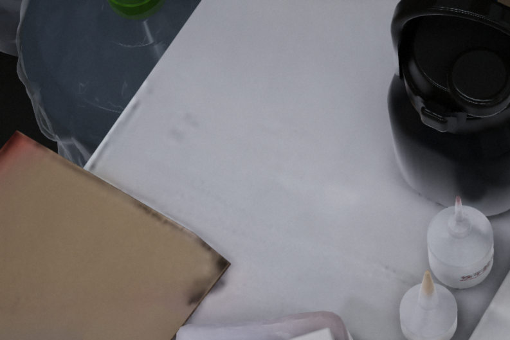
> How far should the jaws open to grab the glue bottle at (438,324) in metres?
0.05
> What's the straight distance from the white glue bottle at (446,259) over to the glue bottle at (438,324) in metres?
0.04
